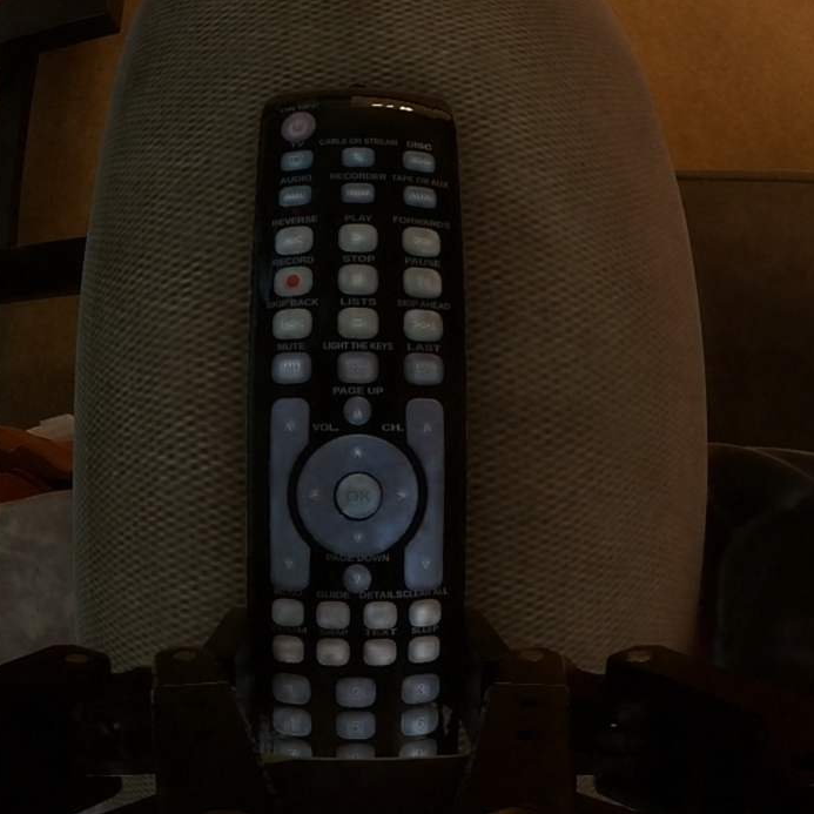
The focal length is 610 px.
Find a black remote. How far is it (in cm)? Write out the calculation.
Pixel: (369, 661)
Endpoints: (246, 419), (467, 419)
Span in pixels = 467 - 246 = 221 px
Real span ≈ 4.8 cm
Distance = focal length * real span / span in pixels = 610 * 4.8 / 221 = 13.2 cm
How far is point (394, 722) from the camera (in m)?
0.122
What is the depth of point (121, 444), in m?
0.183
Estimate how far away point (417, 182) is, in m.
0.135
